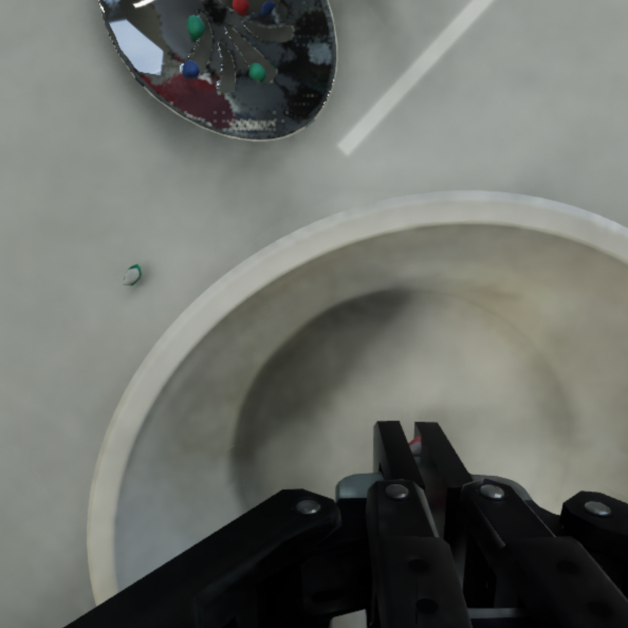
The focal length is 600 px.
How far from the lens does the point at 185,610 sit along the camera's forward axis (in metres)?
0.084

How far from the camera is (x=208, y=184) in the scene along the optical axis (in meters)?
0.168

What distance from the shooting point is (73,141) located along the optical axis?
16.4 centimetres

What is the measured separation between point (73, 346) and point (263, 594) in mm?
99

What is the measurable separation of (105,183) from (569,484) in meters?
0.162

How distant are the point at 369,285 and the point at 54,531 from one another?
0.127 meters

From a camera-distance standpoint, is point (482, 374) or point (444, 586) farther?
point (482, 374)

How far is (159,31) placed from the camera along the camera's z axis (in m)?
0.153

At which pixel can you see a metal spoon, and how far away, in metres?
(139,0), 0.153 metres

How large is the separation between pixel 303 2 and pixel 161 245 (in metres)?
0.074

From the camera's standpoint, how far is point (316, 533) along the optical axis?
107 mm

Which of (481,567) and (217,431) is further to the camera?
(217,431)

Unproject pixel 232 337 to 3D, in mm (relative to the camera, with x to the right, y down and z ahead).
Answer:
(-19, 5, 134)

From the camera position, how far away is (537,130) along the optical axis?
16.8cm

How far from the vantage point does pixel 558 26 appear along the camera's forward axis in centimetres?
16.3

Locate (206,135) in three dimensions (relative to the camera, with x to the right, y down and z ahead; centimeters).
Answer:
(-3.0, -4.9, 16.5)

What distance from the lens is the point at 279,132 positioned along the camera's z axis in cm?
13.8

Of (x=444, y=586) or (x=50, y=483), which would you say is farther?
(x=50, y=483)
